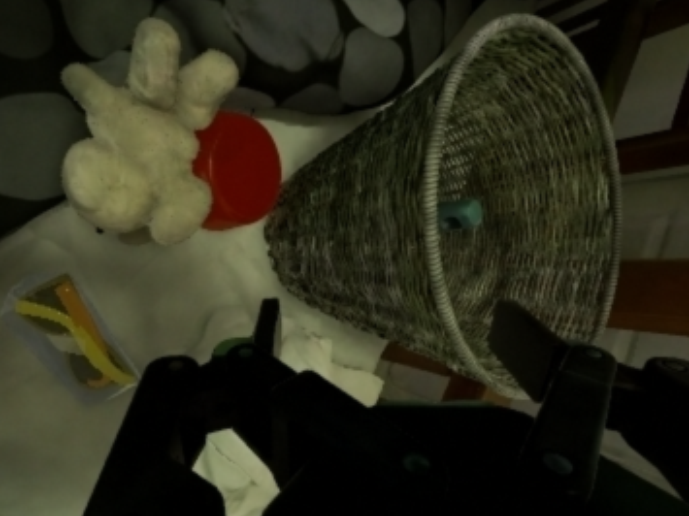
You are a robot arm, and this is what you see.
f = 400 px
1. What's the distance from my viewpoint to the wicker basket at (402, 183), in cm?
25.7 centimeters.
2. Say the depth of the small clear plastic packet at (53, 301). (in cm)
27.9 centimeters.
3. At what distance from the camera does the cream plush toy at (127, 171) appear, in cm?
30.3 centimeters.
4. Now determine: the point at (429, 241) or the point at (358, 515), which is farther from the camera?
The point at (429, 241).
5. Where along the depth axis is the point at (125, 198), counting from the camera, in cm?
30.5 centimeters.
